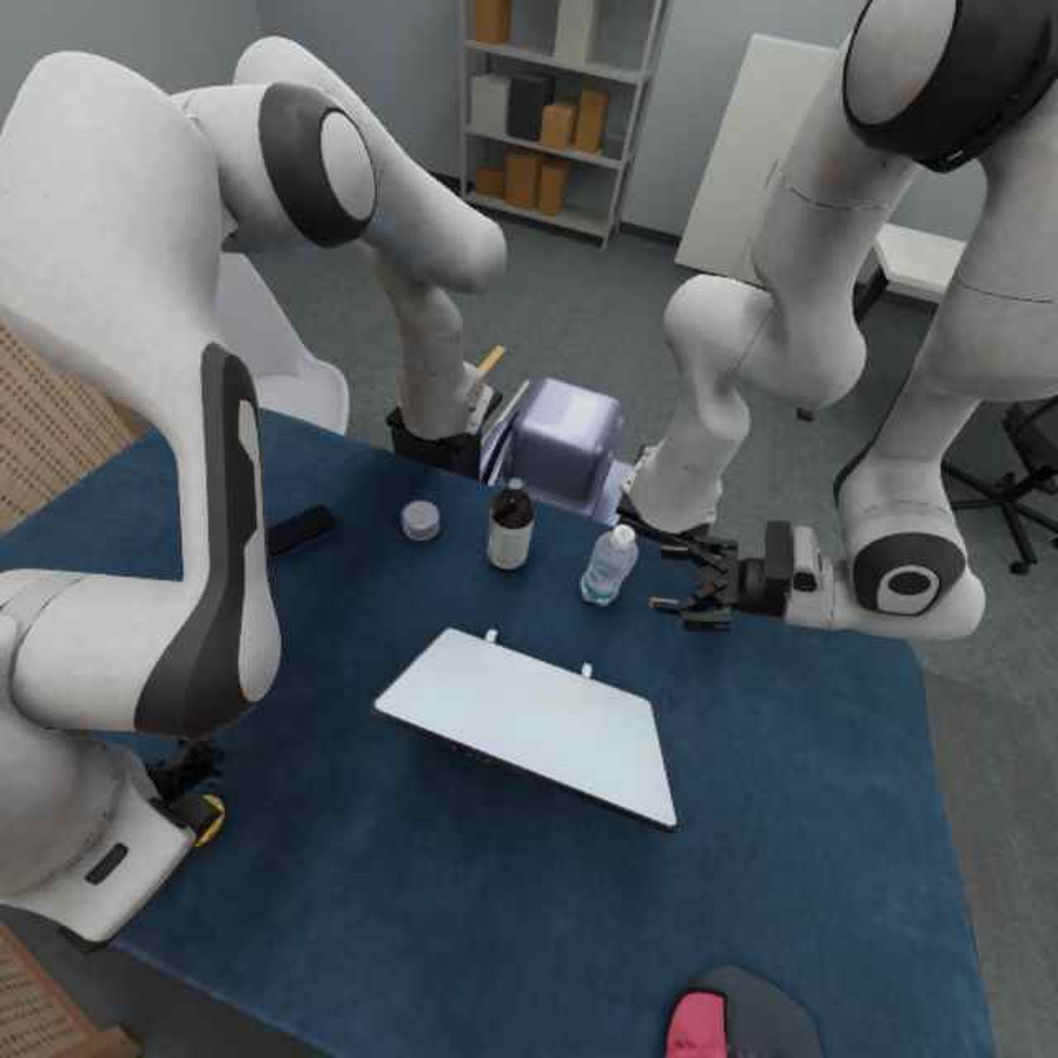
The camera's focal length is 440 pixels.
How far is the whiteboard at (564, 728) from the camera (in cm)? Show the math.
Real size ≈ 29.9 cm
Edge pixels: (407, 666), (667, 770)
Apparent size = √((667 - 407)² + (770 - 666)²) = 280 px
Distance = focal length · real size / apparent size = 440 · 29.9 / 280 = 47.0 cm
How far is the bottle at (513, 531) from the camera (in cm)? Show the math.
Real size ≈ 6.0 cm
Edge pixels: (489, 529), (530, 533)
Apparent size = √((530 - 489)² + (533 - 529)²) = 41 px
Distance = focal length · real size / apparent size = 440 · 6.0 / 41 = 64.4 cm
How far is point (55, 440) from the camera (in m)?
0.952
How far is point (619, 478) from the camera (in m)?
1.398
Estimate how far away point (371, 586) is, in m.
0.684
